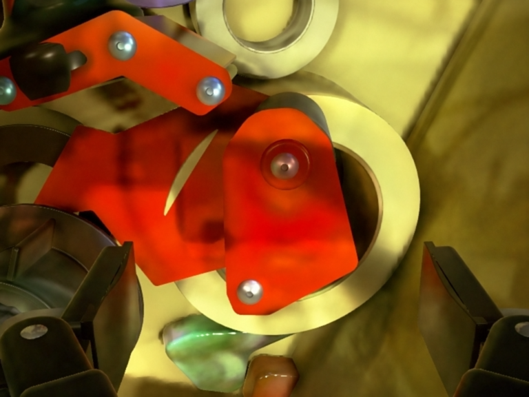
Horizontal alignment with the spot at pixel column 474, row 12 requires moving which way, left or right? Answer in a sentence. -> I'd say right.
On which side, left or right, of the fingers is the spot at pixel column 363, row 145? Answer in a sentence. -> I'm going with right.
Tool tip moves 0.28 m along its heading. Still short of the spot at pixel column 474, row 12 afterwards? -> no
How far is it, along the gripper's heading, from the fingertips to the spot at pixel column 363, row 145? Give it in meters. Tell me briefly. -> Close to 0.117 m.
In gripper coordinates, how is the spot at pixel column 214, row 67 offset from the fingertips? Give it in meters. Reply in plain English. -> 0.018 m to the left, 0.045 m up and 0.045 m forward, gripper frame.
